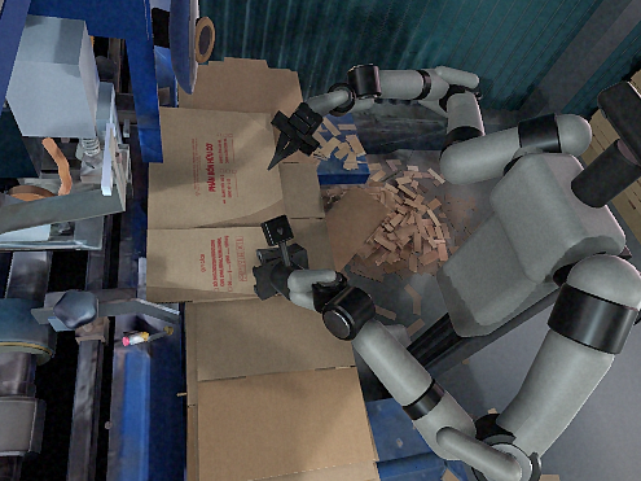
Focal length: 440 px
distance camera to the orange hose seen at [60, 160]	58.6 cm
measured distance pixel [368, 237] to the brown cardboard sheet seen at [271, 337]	149.5 cm
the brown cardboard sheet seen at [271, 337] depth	77.5 cm
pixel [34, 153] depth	61.7 cm
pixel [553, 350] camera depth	56.1 cm
